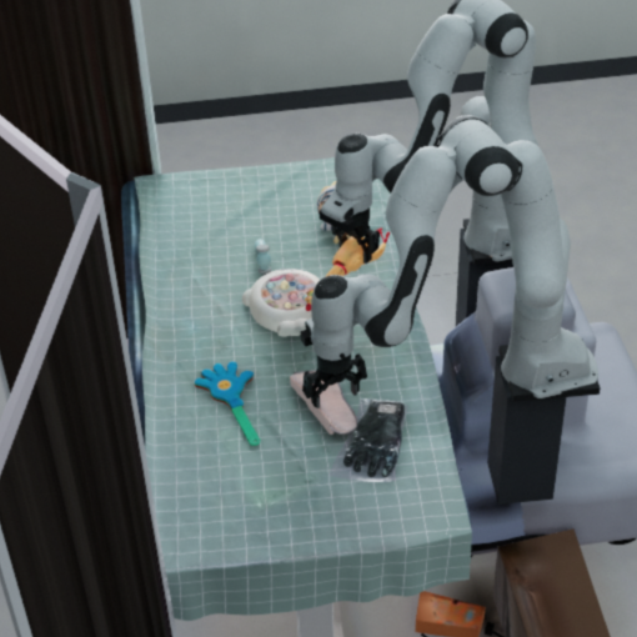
Can you measure the orange power supply @ column 457, row 621 to the black glove @ column 364, row 451?
The direct distance between the orange power supply @ column 457, row 621 and the black glove @ column 364, row 451 works out to 2.4 feet.

For this image, is the camera closer to the black glove @ column 364, row 451 or not, when compared with the orange power supply @ column 457, row 621? True or false?
True

Compute the depth of the blue hand clapper @ column 217, row 379 in camera coordinates.
From the lens, the blue hand clapper @ column 217, row 379 is about 10.2 feet away.

